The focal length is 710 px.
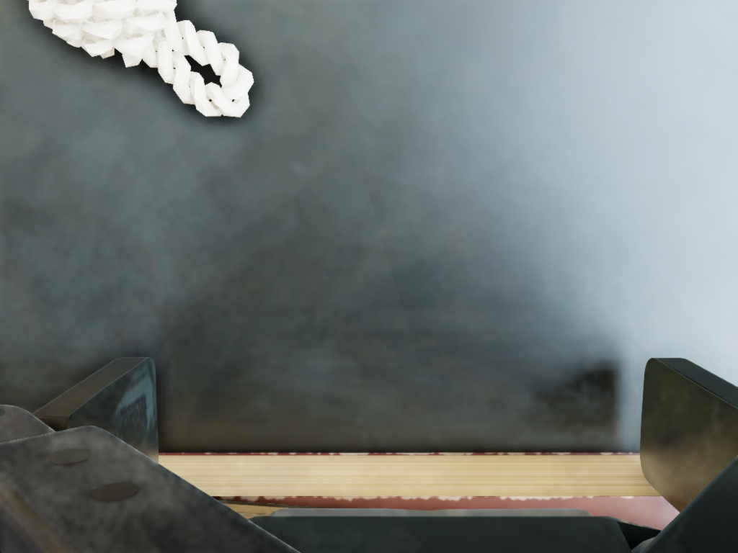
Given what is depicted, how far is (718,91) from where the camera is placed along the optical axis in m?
0.130

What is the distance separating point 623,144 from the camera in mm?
131

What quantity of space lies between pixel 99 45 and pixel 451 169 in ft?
0.209

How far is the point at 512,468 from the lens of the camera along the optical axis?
13.2 cm

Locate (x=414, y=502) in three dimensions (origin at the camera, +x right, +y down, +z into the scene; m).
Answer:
(0.008, 0.039, 0.122)

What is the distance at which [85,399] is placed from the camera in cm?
9.7

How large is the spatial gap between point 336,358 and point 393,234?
2.6 cm

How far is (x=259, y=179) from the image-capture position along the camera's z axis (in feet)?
0.431

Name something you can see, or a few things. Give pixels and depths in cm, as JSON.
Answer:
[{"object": "white rope", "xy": [101, 24], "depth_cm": 11.4}]

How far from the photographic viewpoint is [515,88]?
0.130m

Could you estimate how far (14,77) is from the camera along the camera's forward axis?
0.424ft

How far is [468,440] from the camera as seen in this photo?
0.138 meters

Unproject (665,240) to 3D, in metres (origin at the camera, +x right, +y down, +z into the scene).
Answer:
(0.055, -0.007, 0.133)

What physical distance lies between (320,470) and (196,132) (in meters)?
0.066

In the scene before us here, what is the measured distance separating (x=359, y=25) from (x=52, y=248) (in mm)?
70
